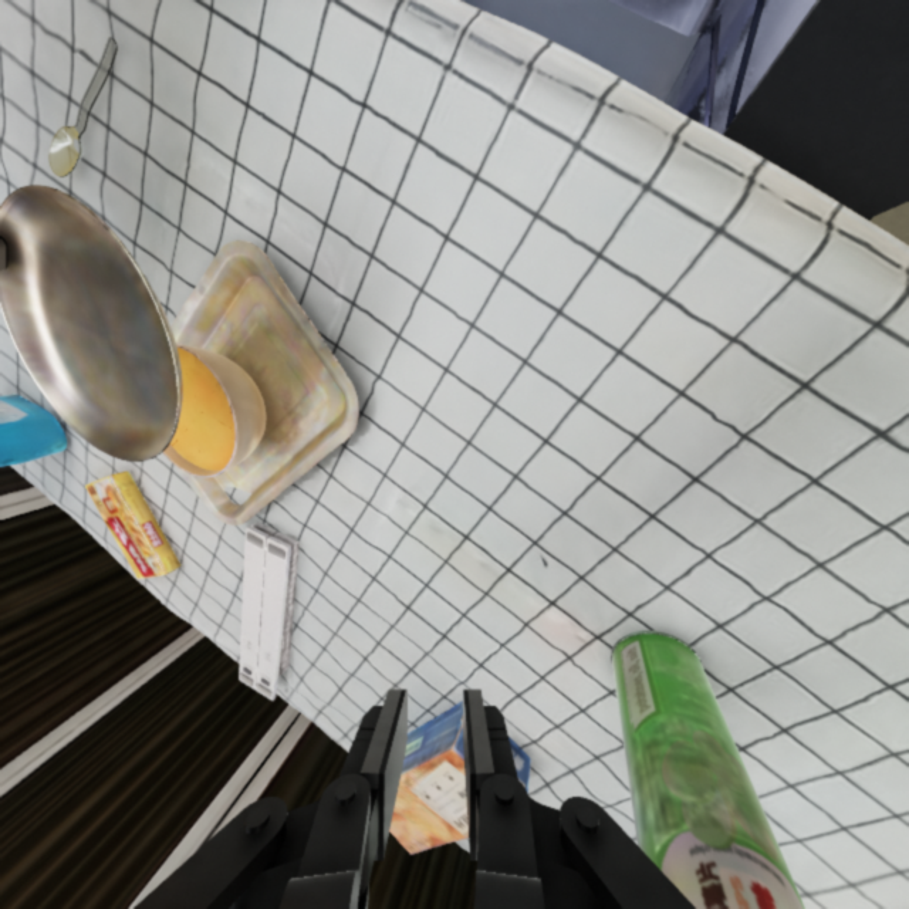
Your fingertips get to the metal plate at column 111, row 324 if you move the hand 18.6 cm to the left, 17.5 cm up and 5.7 cm forward.
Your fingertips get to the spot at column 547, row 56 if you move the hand 6.1 cm to the right, 33.4 cm up and 5.4 cm forward.
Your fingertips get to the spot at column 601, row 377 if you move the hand 10.8 cm to the right, 15.7 cm up and 9.7 cm forward.
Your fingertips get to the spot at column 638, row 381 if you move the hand 12.9 cm to the right, 15.2 cm up and 9.0 cm forward.
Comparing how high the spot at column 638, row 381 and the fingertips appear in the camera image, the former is higher.
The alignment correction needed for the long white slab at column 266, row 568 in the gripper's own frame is 20.9 cm to the left and 1.9 cm down.
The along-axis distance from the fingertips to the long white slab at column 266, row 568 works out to 25.9 cm.
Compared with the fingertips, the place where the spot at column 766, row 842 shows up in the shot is lower.
